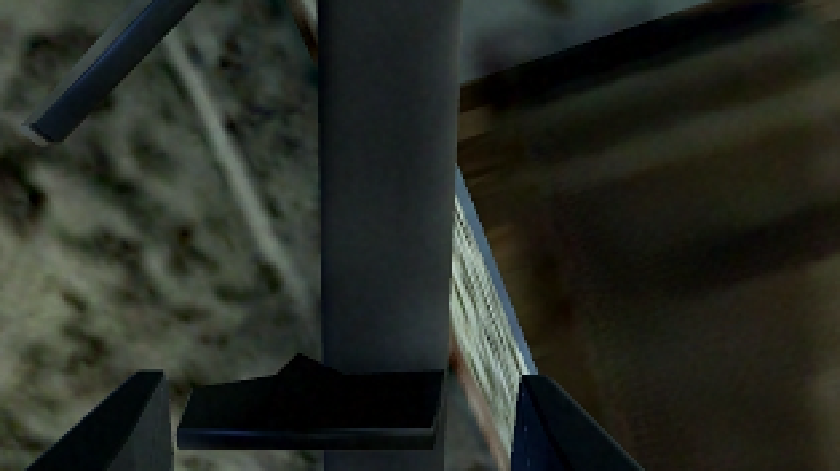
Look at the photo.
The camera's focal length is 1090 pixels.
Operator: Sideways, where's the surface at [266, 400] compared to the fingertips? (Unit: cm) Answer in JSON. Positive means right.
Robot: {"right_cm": -1.1}
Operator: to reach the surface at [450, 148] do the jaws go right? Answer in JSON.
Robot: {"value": true}
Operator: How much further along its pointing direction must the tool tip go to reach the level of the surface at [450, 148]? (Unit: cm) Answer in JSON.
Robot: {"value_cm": 3.6}
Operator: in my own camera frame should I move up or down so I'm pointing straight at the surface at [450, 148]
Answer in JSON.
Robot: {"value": "up"}
